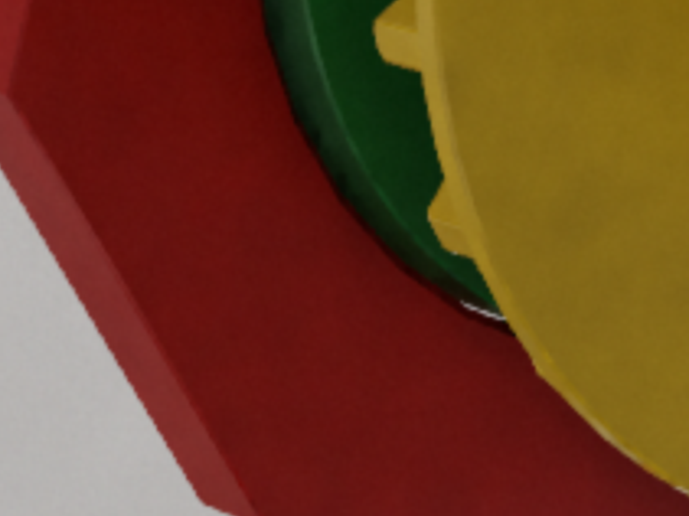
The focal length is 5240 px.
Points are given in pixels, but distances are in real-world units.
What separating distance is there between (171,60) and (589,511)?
2.04 inches

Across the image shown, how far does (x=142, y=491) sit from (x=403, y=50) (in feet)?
1.35

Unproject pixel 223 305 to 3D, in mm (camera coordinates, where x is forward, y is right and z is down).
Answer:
(375, -9, 3)

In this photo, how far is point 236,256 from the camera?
0.38 m

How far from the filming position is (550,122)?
0.35 metres

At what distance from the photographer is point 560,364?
1.147 ft

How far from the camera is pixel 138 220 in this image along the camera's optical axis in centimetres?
37.0

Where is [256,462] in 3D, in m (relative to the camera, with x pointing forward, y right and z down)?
(0.379, -0.006, 0.015)

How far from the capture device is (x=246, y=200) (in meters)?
0.38

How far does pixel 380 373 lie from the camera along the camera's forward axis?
15.08 inches

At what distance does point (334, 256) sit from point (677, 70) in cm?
3.9

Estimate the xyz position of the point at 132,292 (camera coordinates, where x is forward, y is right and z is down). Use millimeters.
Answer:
(371, -15, 2)

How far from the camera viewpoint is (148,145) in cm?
37.0

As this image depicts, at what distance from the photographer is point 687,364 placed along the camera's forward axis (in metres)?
0.35

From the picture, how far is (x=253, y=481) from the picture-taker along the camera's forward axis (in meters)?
0.38
